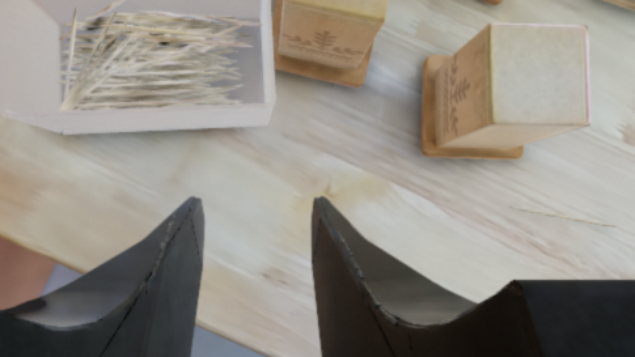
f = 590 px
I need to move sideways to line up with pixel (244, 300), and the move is 1.9 cm to the left.
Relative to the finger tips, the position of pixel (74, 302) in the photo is lower.
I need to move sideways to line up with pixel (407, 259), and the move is 7.0 cm to the right.
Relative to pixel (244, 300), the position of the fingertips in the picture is higher.
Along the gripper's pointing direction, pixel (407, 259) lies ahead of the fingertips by 7.0 cm.
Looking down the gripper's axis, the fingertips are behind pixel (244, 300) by 5.2 cm.
